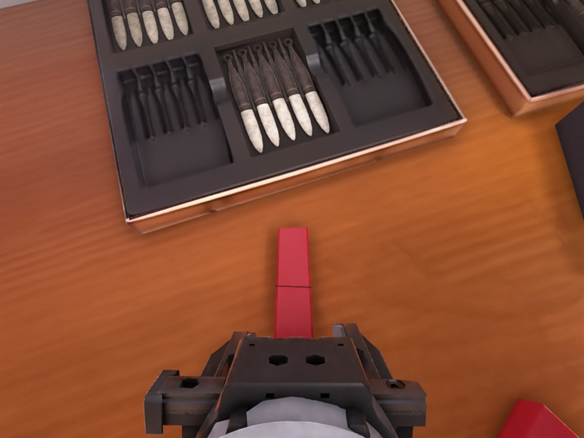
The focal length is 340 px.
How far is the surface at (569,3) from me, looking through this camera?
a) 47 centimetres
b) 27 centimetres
b) 27 centimetres

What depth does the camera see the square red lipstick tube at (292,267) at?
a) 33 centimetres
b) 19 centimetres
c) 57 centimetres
b) 19 centimetres

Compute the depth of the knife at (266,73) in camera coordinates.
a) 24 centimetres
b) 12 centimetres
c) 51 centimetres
a) 24 centimetres

